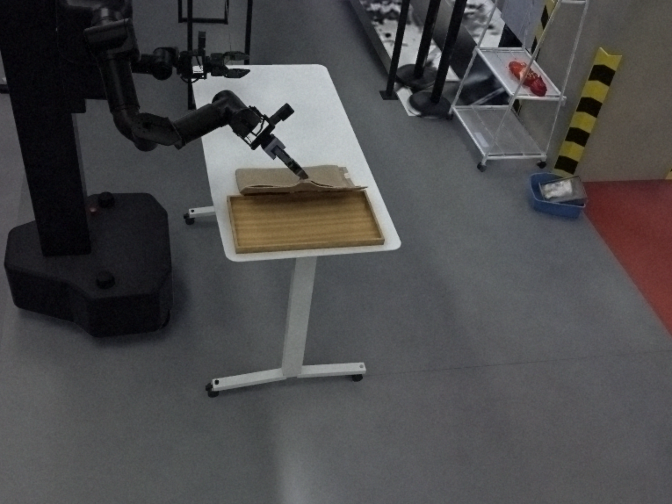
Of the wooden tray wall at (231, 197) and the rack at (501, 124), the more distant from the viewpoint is the rack.
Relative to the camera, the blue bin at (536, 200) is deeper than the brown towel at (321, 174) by 1.31 meters.
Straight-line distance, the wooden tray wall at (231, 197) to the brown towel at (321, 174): 0.35 meters.
